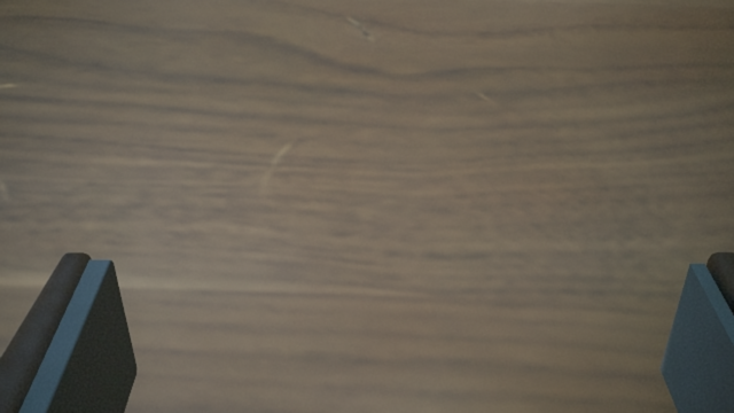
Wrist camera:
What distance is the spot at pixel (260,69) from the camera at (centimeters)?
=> Roughly 23.6 cm
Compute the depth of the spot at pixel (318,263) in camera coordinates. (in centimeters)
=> Roughly 20.0 cm
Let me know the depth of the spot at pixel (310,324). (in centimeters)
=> Roughly 19.0 cm
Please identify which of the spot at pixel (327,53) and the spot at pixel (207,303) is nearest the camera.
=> The spot at pixel (207,303)
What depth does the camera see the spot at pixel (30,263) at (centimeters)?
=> Roughly 19.7 cm
